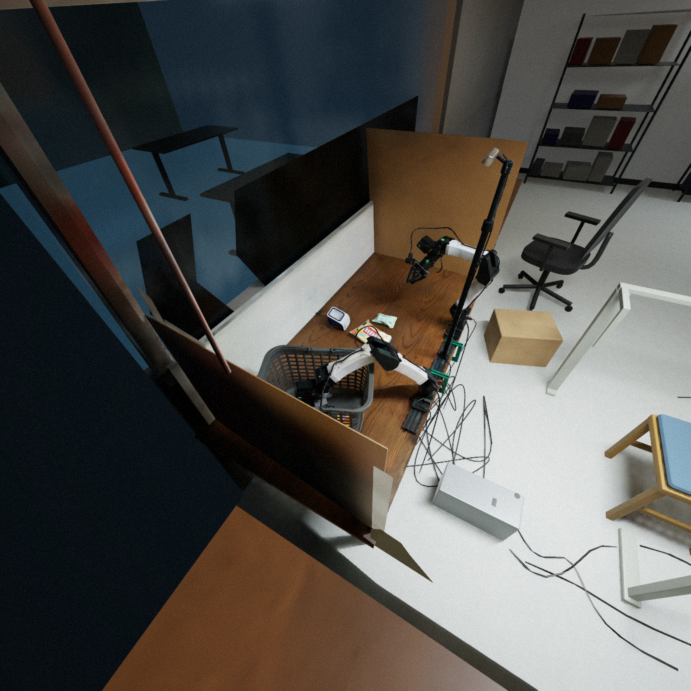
### What depth would a depth sensor at the camera report for the point at column 342, row 486?
A. 1.67 meters
B. 0.92 meters
B

### What depth would a depth sensor at the camera report for the grey plastic basket seen at column 262, row 375?
A. 0.16 meters
B. 0.60 meters
C. 0.31 meters
D. 1.17 meters
D

### What depth would a depth sensor at the camera report for the point at column 510, row 157?
A. 10.50 meters
B. 1.46 meters
C. 2.82 meters
D. 5.45 meters
B

### What depth would a depth sensor at the camera report for the point at column 373, row 254?
A. 2.28 meters
B. 3.89 meters
C. 6.63 meters
D. 11.30 meters
A

### What depth would a depth sensor at the camera report for the point at column 393, row 447?
A. 1.24 meters
B. 2.16 meters
A

### What depth would a depth sensor at the camera report for the point at column 429, row 389?
A. 1.28 meters
B. 0.58 meters
A

### what depth is the point at column 316, row 504 at
A. 0.55 meters
B. 1.10 meters
B

